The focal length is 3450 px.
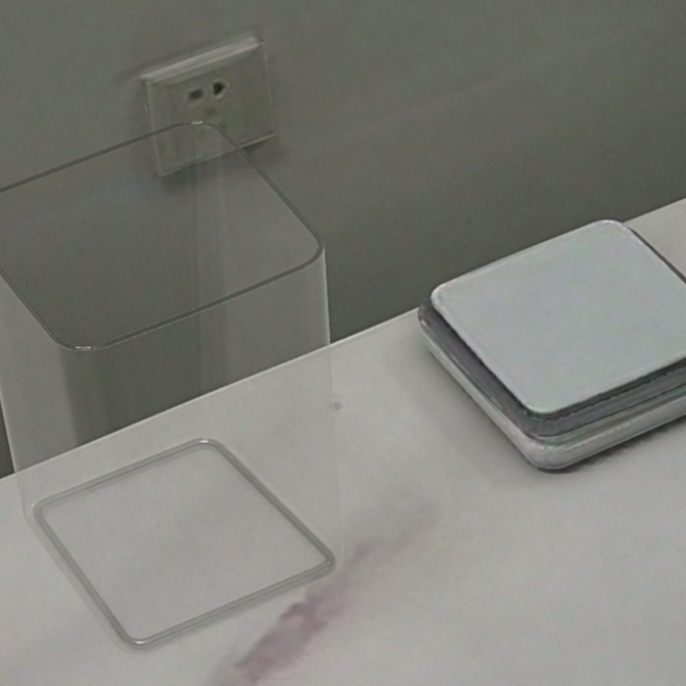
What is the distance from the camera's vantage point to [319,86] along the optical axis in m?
2.451

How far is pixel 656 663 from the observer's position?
1410 mm

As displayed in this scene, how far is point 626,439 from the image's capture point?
151.4 centimetres

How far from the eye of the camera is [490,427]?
5.023 ft

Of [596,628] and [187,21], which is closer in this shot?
[596,628]

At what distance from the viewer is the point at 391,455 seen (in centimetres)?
152.2

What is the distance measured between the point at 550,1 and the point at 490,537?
1.090 m

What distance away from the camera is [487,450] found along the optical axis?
151.9cm

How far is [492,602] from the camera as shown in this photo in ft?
4.741

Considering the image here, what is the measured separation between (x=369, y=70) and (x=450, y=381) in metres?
0.933

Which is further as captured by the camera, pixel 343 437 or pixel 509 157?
pixel 509 157

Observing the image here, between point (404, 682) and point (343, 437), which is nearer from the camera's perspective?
point (404, 682)

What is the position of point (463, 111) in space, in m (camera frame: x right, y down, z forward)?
(0.089, -0.170, 2.530)

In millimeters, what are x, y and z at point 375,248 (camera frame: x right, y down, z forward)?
(24, -70, 2563)

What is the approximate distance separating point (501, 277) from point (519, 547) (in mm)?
154

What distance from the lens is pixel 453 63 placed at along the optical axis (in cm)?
249.9

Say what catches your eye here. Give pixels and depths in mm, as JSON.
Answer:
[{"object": "clear square container", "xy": [176, 234], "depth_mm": 1469}]

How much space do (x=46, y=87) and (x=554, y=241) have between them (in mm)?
820
